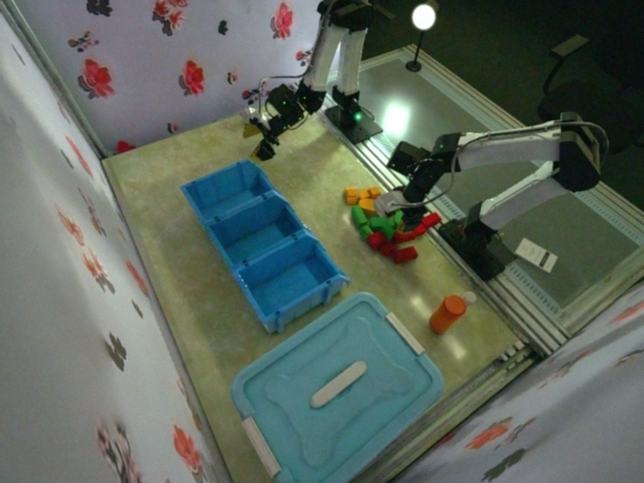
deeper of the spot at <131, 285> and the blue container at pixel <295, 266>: the blue container at pixel <295, 266>
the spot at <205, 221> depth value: 35.2 inches
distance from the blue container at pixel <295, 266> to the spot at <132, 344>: 19.5 inches
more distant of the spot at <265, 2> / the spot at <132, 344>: the spot at <265, 2>
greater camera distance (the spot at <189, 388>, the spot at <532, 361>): the spot at <532, 361>
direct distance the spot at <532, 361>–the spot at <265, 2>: 50.8 inches
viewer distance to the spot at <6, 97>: 20.3 inches
